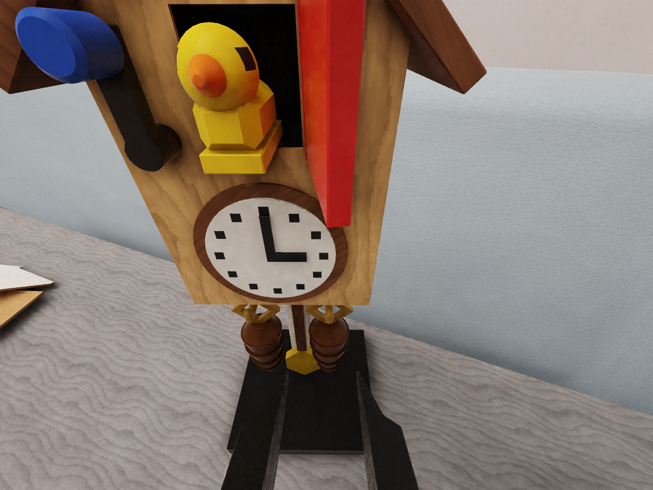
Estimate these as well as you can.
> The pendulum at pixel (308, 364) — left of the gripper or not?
yes
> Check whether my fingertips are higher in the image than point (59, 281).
No.
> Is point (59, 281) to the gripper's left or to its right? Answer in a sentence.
For alignment with point (59, 281), the direction of travel is left.
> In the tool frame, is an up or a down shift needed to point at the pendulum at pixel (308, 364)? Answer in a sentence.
In the end effector's frame, pointing straight at the pendulum at pixel (308, 364) requires the gripper to move down.
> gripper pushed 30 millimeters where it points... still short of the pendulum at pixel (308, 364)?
yes
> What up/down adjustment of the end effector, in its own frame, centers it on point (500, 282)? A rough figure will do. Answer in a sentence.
In the gripper's frame, the vertical correction needed to align with point (500, 282) is 4 centimeters down.
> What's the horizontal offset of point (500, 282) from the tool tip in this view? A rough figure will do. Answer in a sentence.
With respect to the gripper tips, the lateral displacement of point (500, 282) is 21 centimeters to the right.
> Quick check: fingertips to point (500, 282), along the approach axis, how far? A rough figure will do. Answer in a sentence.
To be level with point (500, 282), the gripper must still advance 18 centimeters.
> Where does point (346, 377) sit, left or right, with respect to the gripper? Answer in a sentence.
Compared with the jaws, point (346, 377) is off to the right.
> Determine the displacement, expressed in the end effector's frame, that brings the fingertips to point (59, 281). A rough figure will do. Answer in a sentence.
Using the gripper's own axes, the move from the fingertips to point (59, 281) is 34 centimeters to the left, 5 centimeters down and 20 centimeters forward.
